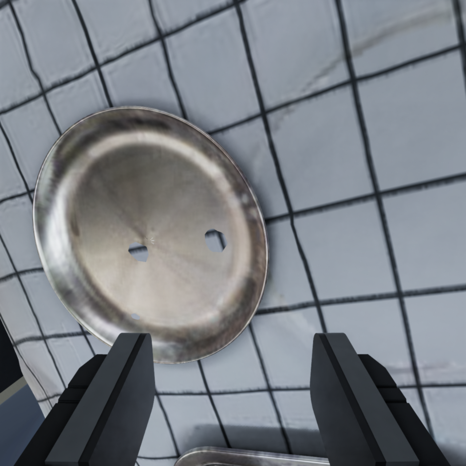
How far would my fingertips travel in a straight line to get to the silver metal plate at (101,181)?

approx. 142 millimetres

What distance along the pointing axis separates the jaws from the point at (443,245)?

approx. 67 millimetres

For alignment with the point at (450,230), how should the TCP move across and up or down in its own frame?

right by 91 millimetres, then up by 18 millimetres

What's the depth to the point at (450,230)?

approx. 143 millimetres

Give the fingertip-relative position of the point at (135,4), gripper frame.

left by 45 millimetres, then up by 114 millimetres, then forward by 111 millimetres

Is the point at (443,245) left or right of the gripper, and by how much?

right by 89 millimetres

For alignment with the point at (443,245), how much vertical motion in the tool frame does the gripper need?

up by 11 millimetres

